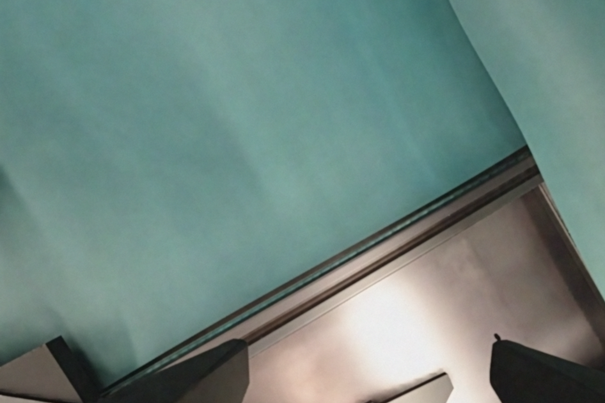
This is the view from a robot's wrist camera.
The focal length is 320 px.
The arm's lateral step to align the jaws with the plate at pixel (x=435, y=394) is 6 cm to the right.
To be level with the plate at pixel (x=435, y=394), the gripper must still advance 12 cm.
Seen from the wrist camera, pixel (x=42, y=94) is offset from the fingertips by 16 cm to the left.
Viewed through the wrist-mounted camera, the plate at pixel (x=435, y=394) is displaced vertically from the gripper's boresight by 9 cm down.
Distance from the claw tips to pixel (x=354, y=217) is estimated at 13 cm.
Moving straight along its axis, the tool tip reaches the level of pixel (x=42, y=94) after 11 cm.
